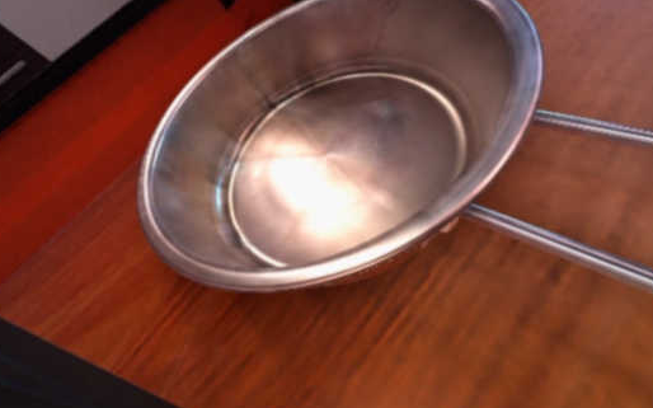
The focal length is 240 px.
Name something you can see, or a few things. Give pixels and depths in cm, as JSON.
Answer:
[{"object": "silver metal vessel", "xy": [357, 155], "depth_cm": 7.8}]

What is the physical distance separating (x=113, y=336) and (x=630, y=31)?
0.183m

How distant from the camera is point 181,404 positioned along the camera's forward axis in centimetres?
6.3

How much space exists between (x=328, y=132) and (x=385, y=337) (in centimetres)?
6.6

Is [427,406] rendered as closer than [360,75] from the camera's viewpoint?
Yes

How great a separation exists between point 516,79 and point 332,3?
69 mm

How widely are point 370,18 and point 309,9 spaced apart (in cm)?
2.2

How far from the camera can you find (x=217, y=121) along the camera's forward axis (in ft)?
0.298

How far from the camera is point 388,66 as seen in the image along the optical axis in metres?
0.090

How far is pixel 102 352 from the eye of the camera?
0.255 ft

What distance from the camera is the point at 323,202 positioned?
0.074 metres

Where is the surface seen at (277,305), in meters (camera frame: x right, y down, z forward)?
(-0.014, 0.027, 0.066)

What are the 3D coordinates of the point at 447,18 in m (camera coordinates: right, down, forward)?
(0.032, -0.050, 0.062)

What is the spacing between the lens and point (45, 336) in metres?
0.090

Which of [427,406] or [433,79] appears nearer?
[427,406]

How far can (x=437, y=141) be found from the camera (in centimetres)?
7.1

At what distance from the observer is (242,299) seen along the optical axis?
0.230 ft

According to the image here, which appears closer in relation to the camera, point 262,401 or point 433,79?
point 262,401
